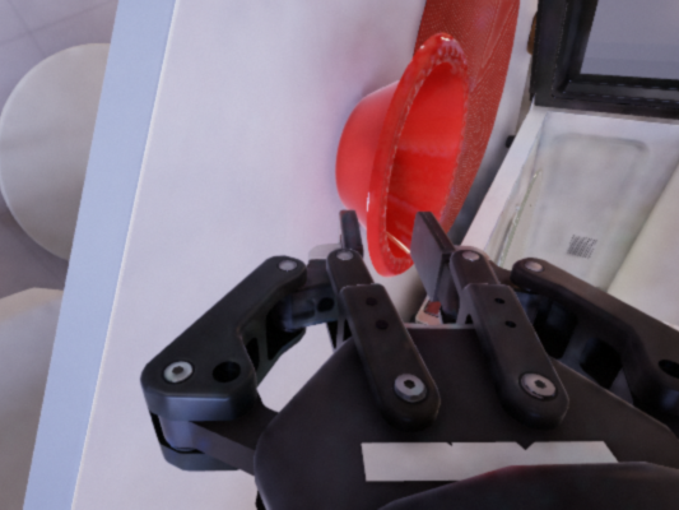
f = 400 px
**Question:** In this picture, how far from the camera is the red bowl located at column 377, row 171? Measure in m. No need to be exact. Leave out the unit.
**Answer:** 0.20

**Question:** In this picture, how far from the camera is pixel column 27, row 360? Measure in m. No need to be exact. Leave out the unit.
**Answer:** 0.38

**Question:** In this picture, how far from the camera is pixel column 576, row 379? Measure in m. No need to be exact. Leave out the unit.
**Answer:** 0.09

